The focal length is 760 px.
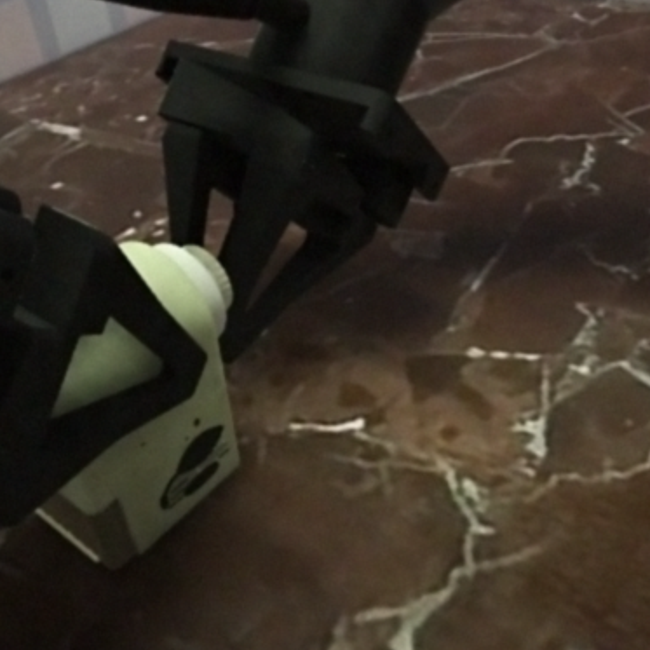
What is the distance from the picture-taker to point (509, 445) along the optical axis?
10.47 inches

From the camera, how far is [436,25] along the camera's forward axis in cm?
60.8

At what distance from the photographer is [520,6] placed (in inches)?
24.83

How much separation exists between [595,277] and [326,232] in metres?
0.13

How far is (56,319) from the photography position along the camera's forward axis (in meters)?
0.15

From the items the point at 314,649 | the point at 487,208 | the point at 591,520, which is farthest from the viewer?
the point at 487,208

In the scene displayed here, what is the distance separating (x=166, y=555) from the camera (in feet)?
0.77

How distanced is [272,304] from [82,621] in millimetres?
130

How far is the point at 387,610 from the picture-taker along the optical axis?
0.22 metres

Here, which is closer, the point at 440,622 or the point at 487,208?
the point at 440,622

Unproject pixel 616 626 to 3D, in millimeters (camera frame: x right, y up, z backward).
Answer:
(81, -84, -212)

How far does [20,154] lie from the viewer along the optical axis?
471mm

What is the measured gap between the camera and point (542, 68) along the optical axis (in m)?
0.53

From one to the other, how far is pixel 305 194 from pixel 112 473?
4.34 inches

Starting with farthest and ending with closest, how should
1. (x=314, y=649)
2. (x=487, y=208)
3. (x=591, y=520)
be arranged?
1. (x=487, y=208)
2. (x=591, y=520)
3. (x=314, y=649)

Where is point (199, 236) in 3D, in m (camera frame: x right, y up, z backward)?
(-0.047, 0.033, -0.281)

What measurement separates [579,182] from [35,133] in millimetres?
338

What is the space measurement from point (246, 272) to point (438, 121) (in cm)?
25.3

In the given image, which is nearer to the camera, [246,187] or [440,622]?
[440,622]

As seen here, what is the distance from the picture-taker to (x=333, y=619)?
216 millimetres

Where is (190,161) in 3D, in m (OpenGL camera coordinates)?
(-0.048, 0.058, -0.269)

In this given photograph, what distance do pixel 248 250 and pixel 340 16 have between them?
8.4 centimetres
